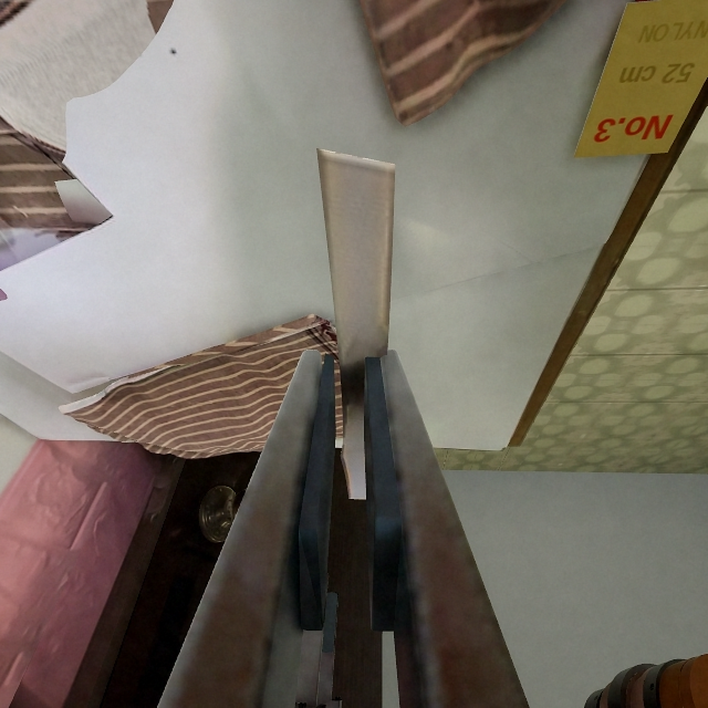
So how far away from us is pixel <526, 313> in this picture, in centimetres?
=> 20.5 cm
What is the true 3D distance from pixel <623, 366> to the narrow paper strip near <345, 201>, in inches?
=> 66.3 in
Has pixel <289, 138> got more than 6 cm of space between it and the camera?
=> yes
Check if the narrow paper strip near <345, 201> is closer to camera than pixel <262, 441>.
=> yes
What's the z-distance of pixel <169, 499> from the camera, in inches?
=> 17.9 in
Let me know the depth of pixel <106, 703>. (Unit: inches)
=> 13.6 in
